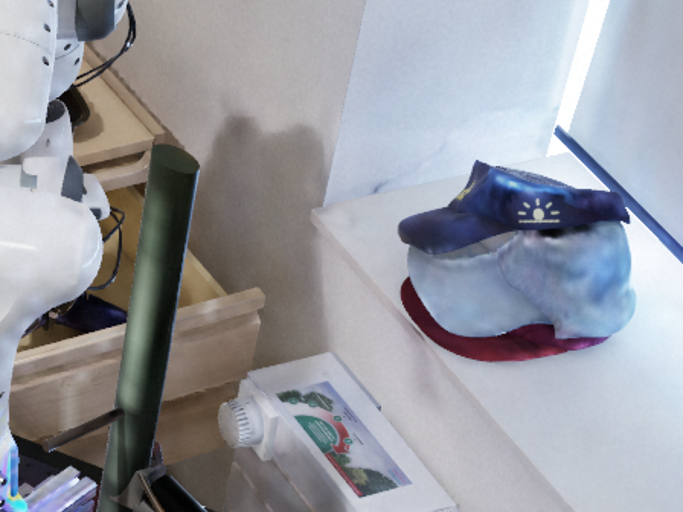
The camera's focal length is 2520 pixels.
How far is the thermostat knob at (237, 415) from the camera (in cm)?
312.5
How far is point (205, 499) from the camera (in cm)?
366.4
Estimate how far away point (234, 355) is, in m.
3.23
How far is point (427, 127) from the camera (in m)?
3.17
